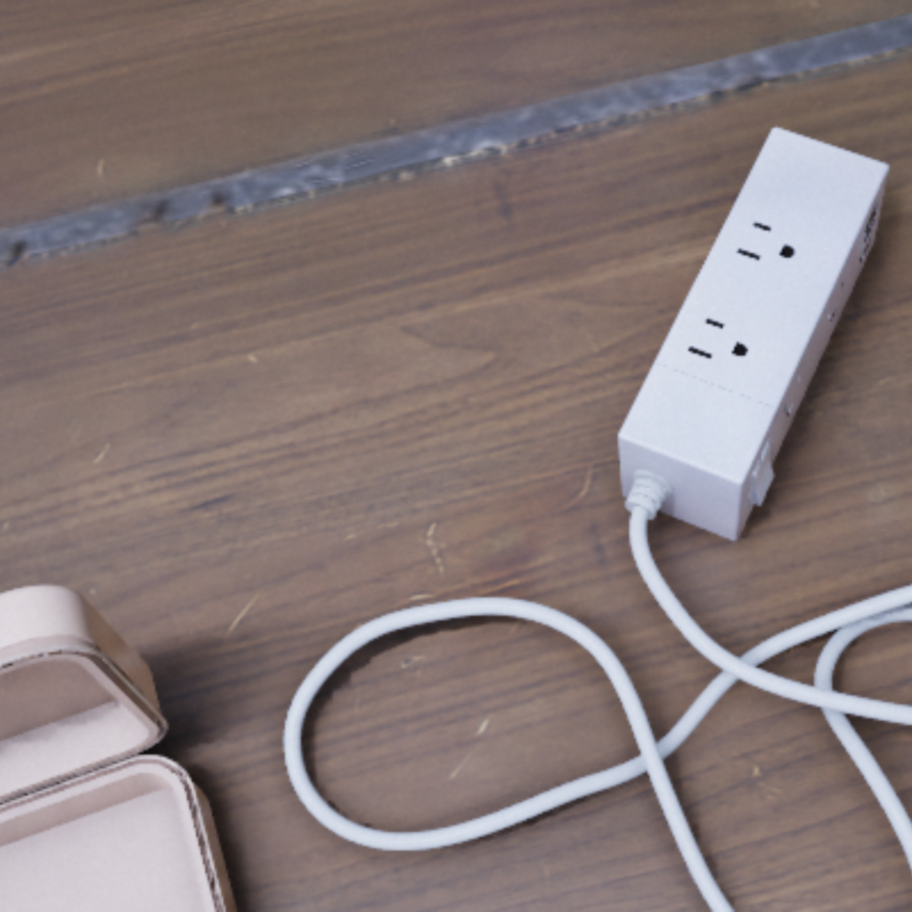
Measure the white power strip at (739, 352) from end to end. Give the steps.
Actual span ≈ 14.8 cm
Opposite edges: (670, 515), (829, 143)
Span in pixels = √((829 − 670)² + (515 − 143)²) = 405 px
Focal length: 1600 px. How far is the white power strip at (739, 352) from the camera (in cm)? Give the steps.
Depth = focal length × actual span / span in pixels = 1600 × 14.8 / 405 = 58.5 cm
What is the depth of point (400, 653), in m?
0.562
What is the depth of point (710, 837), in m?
0.528
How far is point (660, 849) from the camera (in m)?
0.527
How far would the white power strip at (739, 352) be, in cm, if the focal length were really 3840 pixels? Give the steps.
Depth = focal length × actual span / span in pixels = 3840 × 14.8 / 405 = 140.3 cm
